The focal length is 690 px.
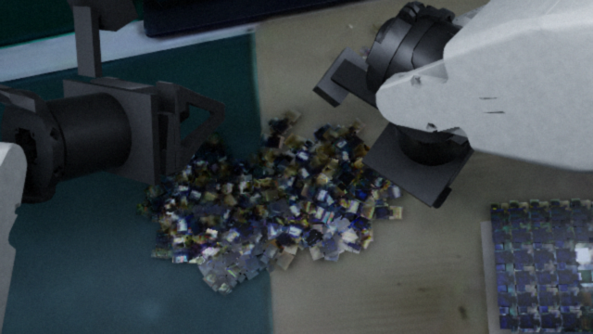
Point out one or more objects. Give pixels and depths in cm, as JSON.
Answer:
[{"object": "circuit board panel", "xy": [529, 276], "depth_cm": 60.4}, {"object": "flat rectangular sheet", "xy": [493, 288], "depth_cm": 61.0}]

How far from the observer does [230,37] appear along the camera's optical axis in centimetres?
72.9

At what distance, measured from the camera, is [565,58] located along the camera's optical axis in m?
0.318

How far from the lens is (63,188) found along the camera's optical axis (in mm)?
720

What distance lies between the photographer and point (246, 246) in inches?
26.06

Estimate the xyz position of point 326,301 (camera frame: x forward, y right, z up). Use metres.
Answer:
(0.637, 0.028, -0.125)

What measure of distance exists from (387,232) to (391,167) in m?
0.120

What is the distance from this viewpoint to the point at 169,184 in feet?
2.269

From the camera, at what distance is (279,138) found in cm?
68.4

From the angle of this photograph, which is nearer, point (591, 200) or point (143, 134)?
point (143, 134)

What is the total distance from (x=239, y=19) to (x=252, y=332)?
0.320 m

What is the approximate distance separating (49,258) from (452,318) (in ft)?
1.323

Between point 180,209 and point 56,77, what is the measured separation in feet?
0.710

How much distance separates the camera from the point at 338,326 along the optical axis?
0.630 m

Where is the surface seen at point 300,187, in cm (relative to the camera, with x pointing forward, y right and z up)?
(67.0, 0.4, -2.0)

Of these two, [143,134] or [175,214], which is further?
[175,214]

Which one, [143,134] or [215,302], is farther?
[215,302]

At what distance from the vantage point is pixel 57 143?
0.443 metres
